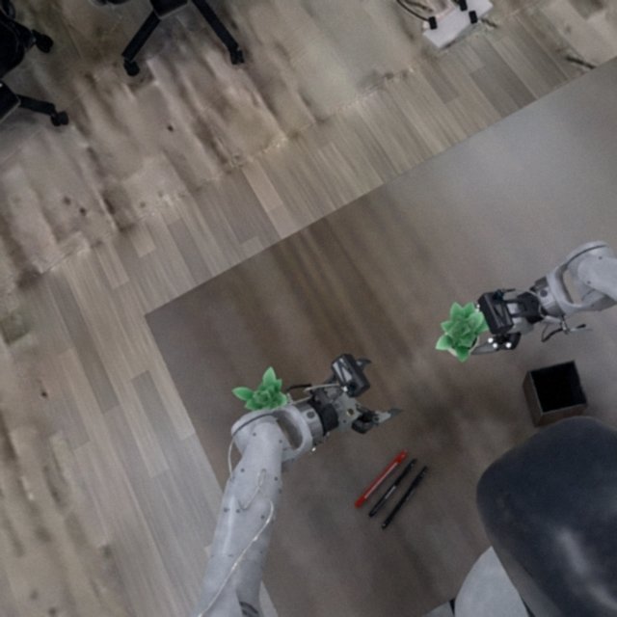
Of the chair at pixel x=172, y=7 and the black pen holder at pixel x=555, y=390, the more distant from the viewpoint is the chair.
Comparing how far the surface at x=435, y=36 and the surface at x=595, y=401 are from the camera, the nearer is the surface at x=595, y=401.
The range from the camera to the surface at x=488, y=386 is 1.48 metres.
Seen from the camera, the surface at x=453, y=361 lies at a depth of 1.50 metres.
Depth-wise, of the surface at x=321, y=351 and the surface at x=551, y=413, the nearer is the surface at x=551, y=413.
Checking the green plant at pixel x=471, y=326 against the surface at x=455, y=183, the one with less depth is the green plant at pixel x=471, y=326.
